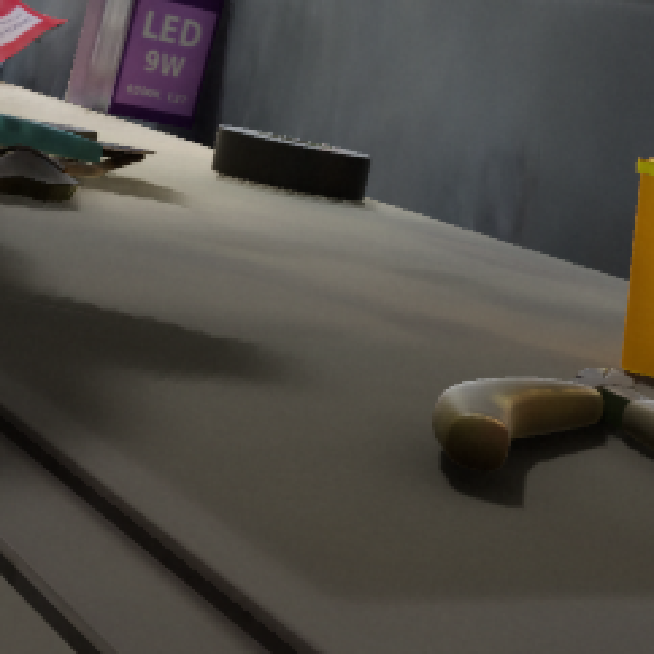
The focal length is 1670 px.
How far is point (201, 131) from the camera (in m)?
0.99
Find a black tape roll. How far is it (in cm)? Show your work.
Position in the image: (233, 158)
Edges: (215, 148), (366, 179)
Size in the image = √((366 − 215)² + (179 − 148)²) = 154 px
True size ≈ 6.5 cm
Depth = focal length × true size / size in the image = 1670 × 6.5 / 154 = 70.5 cm
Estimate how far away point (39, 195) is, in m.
0.48
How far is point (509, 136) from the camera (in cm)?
75.8
